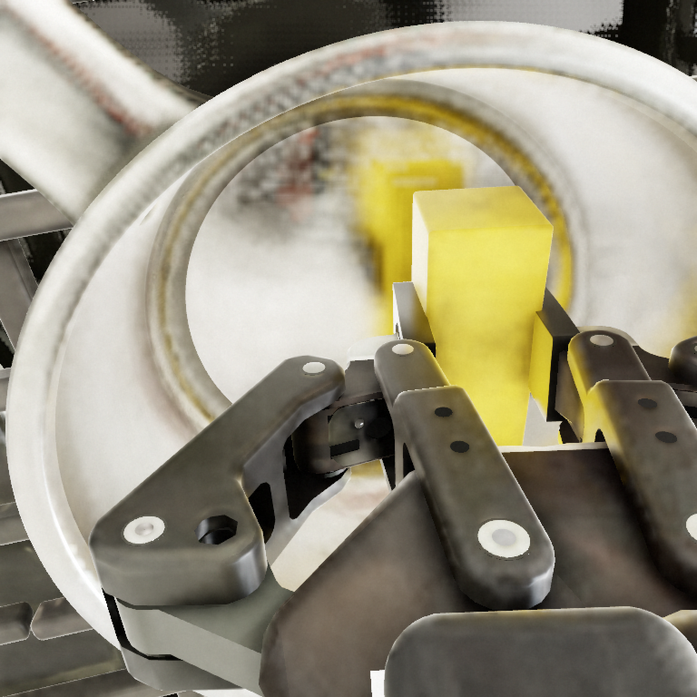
depth from camera for the spot at column 28, row 19
Reply in plain English.
=> The spot at column 28, row 19 lies at roughly 76 mm from the camera.
Estimate how far from the lens the spot at column 311, row 220 is. Reply in plain English.
=> The spot at column 311, row 220 appears at a camera distance of 174 mm.
Compute the depth of the spot at column 524, row 527 in camera coordinates. Reply in plain English.
=> The distance between the lens and the spot at column 524, row 527 is 76 mm.
Give the depth of the spot at column 456, row 11 relative to the camera. Reply in plain English.
=> Looking through the camera, the spot at column 456, row 11 is about 214 mm away.
Is the spot at column 5, row 271 nearer than 400 mm to the camera or not? (Y/N)
=> Y
From the viewpoint of this shot, is the spot at column 311, row 525 under 80 mm away? (Y/N)
=> N
Estimate depth: the spot at column 501, row 10. Reply in plain English.
=> The depth of the spot at column 501, row 10 is 216 mm.
